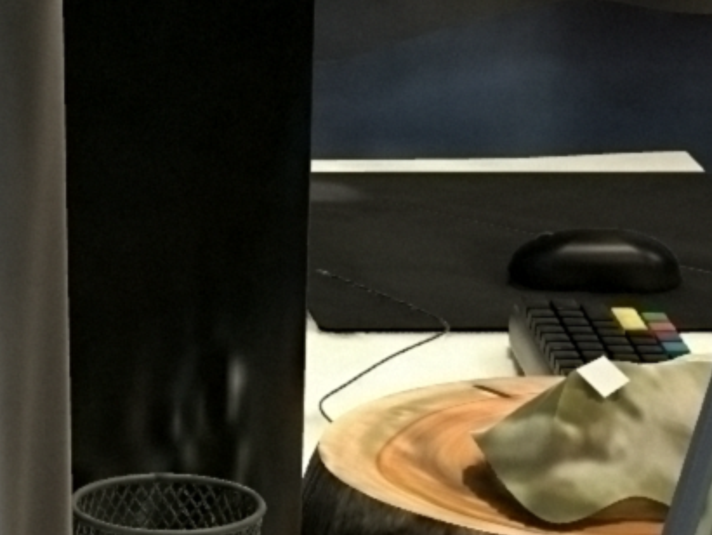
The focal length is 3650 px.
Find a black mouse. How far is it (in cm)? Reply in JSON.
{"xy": [594, 254], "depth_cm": 238.5}
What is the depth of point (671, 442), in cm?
171.6
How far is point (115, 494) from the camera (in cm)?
167.6
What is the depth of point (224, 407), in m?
1.702
